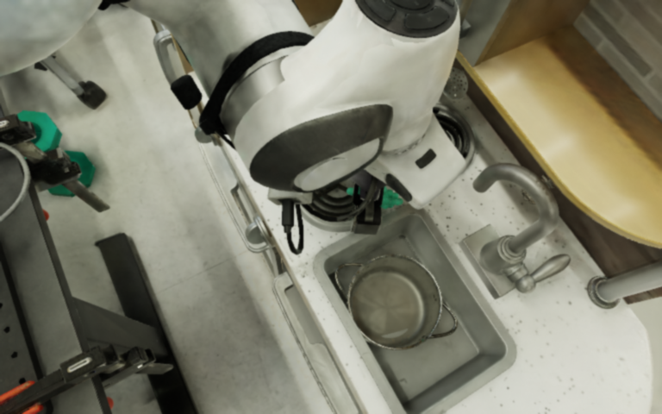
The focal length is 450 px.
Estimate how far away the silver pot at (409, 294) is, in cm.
60.9
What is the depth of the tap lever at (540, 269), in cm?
57.4
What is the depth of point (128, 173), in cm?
125.2
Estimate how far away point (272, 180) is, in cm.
31.5
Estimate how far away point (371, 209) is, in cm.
49.5
